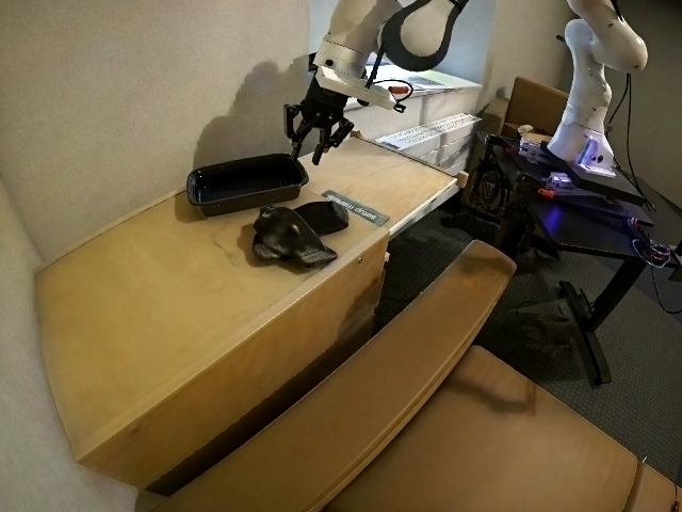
(1) What distance is the spot at (398, 246) from the camera at?
a: 5.4 ft
b: 10.9 ft
Solution: a
(2) Estimate the camera's range to the black container @ (254, 178).
a: 3.0 ft
b: 2.1 ft
Solution: b
(3) How far back from the lens is the printed paper @ (415, 78)?
a: 2.1 ft
b: 4.6 ft
c: 0.9 ft
Solution: b
(4) What distance is the spot at (317, 284) from the camera at?
a: 1.4 ft
b: 0.5 ft
c: 0.9 ft
Solution: a
(5) For the log: distance between the black container @ (254, 178) and the printed paper @ (415, 78)?
a: 18.7 ft
b: 3.9 ft
c: 8.5 ft
d: 1.8 ft
Solution: b
(6) In terms of distance from the camera, by what margin does the spot at (559, 97) exceed the spot at (222, 396)?
a: 2.3 ft
b: 1.4 ft
c: 3.7 ft
d: 5.9 ft
Solution: c
(7) Give the depth of the spot at (549, 93) relative to the camera.
a: 5.0 ft
b: 2.6 ft
Solution: a
